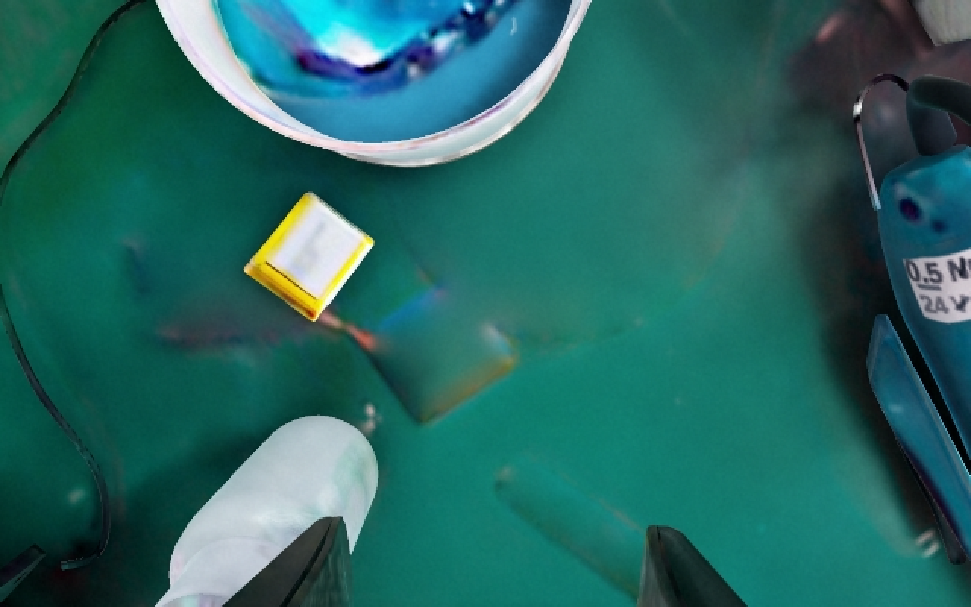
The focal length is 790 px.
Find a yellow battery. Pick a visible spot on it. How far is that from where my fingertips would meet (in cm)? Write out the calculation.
Where the fingertips would meet: at (488, 566), depth ≈ 9.9 cm
Yellow battery: at (305, 261), depth ≈ 21.2 cm
Ahead = object depth - fingertip depth = 21.2 - 9.9 = 11.3 cm
Right of the fingertips ≈ -4.8 cm
Down from the fingertips ≈ -4.4 cm
Distance = sqrt(ahead^2 + right^2 + down^2) = sqrt(11.3^2 + (-4.8)^2 + (-4.4)^2) = 13.0 cm
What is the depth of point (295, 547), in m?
0.09
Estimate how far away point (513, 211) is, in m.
0.22
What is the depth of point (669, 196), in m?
0.21
